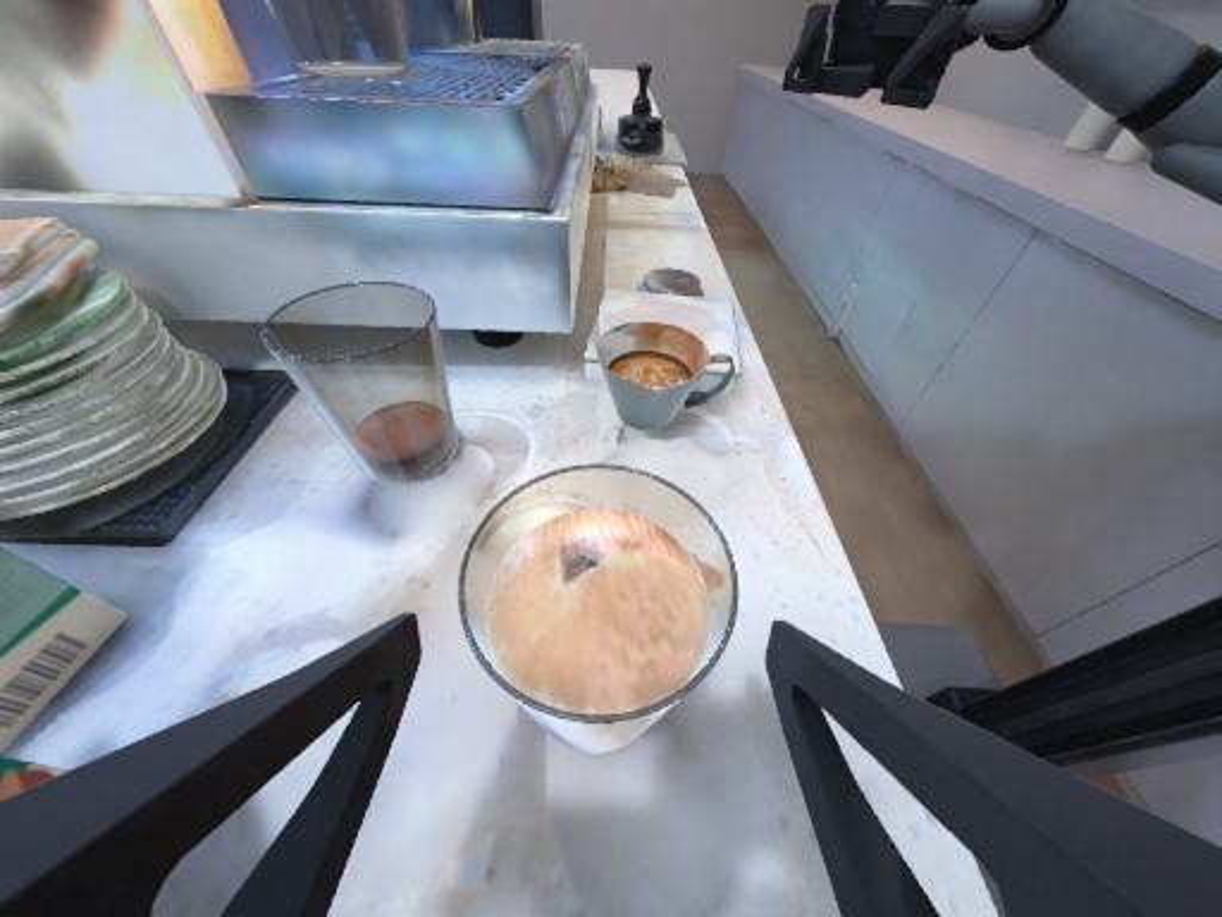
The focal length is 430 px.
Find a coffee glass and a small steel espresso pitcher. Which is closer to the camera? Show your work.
Coffee glass: at (609, 555), depth ≈ 14.5 cm
Small steel espresso pitcher: at (638, 388), depth ≈ 25.1 cm
Depths: 14.5 < 25.1
Answer: coffee glass
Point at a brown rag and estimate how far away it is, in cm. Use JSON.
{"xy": [645, 175], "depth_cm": 75.4}
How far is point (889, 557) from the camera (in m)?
1.24
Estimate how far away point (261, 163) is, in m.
0.24
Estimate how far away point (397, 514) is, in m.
0.24
